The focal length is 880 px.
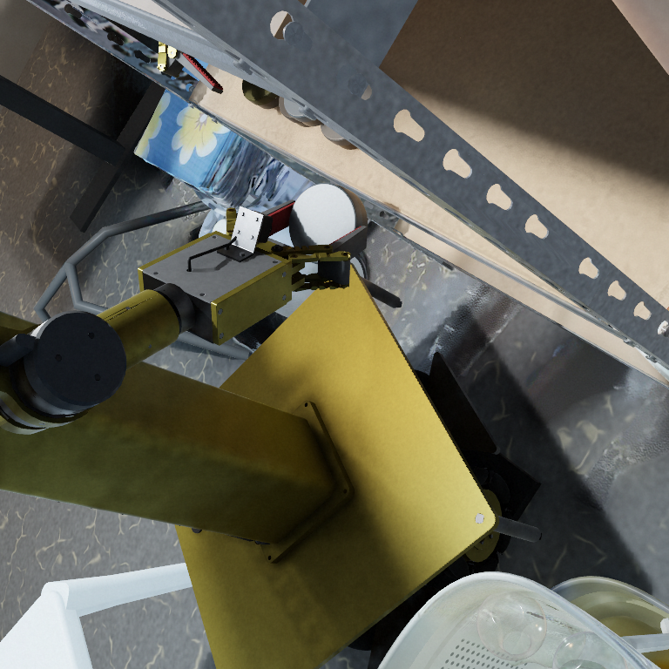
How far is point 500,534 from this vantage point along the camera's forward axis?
4.366ft

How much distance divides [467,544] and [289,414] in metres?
0.34

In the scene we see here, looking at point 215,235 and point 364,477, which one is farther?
point 364,477

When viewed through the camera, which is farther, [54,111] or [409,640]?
[54,111]

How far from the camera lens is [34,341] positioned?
0.54 meters

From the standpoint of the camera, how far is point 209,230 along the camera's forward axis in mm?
1779

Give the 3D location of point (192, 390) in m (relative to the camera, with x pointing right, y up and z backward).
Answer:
(-0.183, -0.072, -1.131)

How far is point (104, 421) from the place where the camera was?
3.151 feet

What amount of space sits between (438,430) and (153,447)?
374mm

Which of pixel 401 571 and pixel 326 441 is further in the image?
pixel 326 441

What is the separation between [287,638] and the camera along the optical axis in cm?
121.9

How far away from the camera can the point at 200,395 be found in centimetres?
113.7

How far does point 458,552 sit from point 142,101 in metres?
1.86

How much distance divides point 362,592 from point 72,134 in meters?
1.70

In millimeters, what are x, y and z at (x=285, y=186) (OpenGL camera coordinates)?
(-89, 267, -1596)

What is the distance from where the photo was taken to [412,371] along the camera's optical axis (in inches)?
48.03

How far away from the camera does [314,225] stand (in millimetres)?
858
